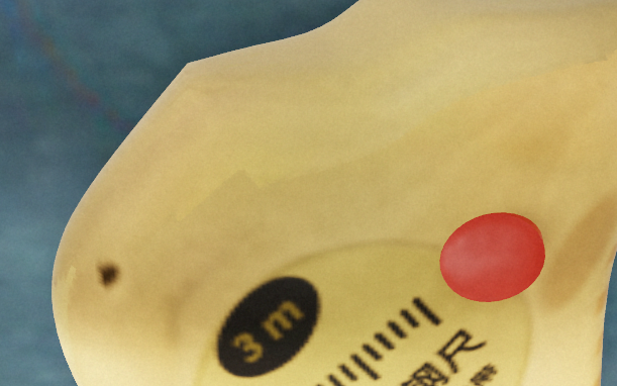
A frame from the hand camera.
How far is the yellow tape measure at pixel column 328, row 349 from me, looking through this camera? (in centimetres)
10.8 centimetres

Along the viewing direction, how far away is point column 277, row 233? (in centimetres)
10.4 centimetres

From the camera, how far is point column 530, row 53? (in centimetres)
9.7 centimetres

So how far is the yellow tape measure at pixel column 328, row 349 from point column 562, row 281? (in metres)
0.027 metres

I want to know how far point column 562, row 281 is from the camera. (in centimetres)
11.1 centimetres

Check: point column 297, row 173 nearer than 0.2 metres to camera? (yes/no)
yes

